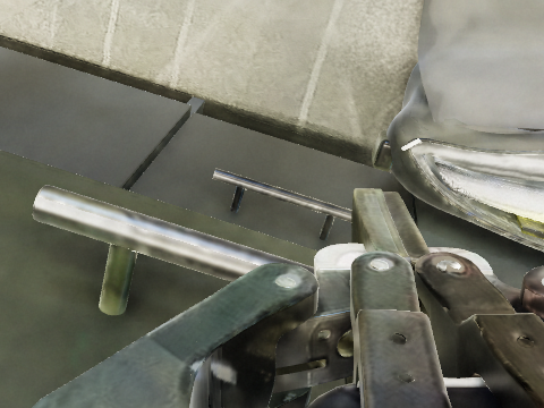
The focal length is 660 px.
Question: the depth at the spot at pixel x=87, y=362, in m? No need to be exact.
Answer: 0.20

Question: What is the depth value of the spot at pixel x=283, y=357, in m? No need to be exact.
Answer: 0.12

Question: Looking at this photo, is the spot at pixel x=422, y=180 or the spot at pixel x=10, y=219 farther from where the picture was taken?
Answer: spot at pixel x=422, y=180

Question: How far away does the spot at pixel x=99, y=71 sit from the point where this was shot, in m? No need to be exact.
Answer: 0.99

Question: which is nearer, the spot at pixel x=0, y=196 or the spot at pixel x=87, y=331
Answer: spot at pixel x=87, y=331

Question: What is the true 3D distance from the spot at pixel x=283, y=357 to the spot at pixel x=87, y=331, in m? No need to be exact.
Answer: 0.10

